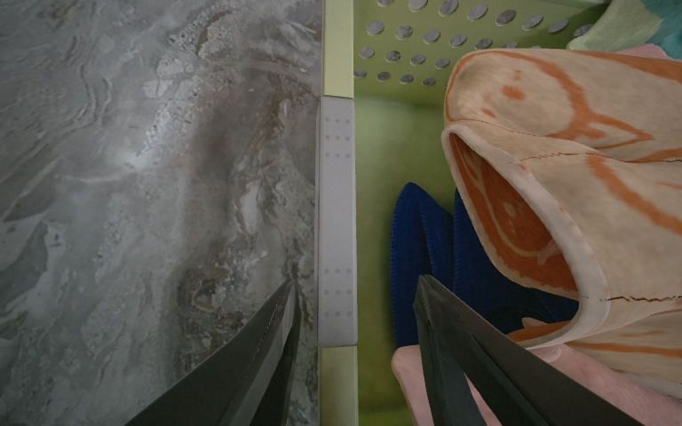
Looking at the spot at (x=513, y=366) and the spot at (x=169, y=71), the one further back is the spot at (x=169, y=71).
The range from the camera to the spot at (x=492, y=25) is 135 mm.
Between the spot at (x=455, y=378) and the spot at (x=263, y=295), the one more in the foreground is the spot at (x=455, y=378).
The spot at (x=59, y=151) is at a depth of 150 mm.
From where the picture was taken, the spot at (x=559, y=311) is about 140 mm away.
